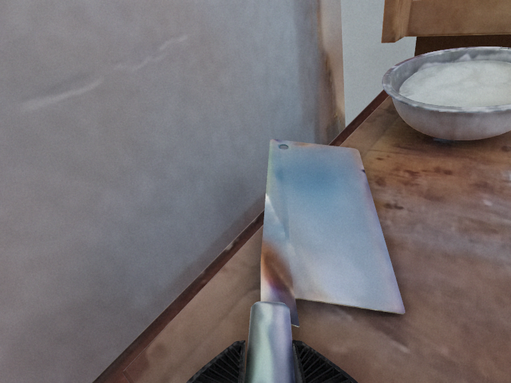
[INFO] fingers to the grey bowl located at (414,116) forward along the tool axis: 6 inches
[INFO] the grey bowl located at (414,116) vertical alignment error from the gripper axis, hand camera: 6 inches up
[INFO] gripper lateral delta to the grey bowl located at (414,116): 6 inches to the right
